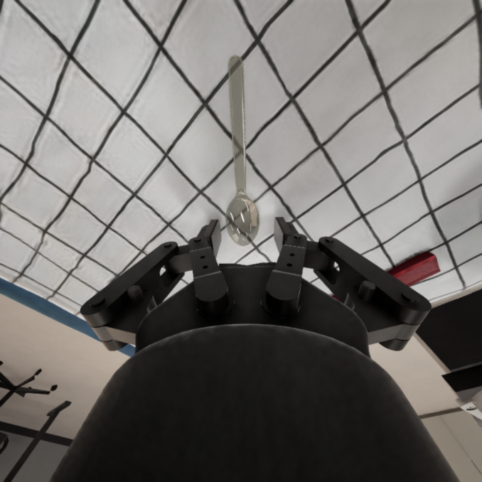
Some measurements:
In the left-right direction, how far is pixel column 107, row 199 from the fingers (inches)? left: 5.0 in
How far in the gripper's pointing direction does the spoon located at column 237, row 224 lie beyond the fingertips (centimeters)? 0.9 cm
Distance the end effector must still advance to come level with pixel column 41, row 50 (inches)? 0.4 in
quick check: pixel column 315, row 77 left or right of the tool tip right
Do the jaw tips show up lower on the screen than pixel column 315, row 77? yes
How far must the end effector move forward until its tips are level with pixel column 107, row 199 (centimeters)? 1.0 cm
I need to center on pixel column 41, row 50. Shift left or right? left
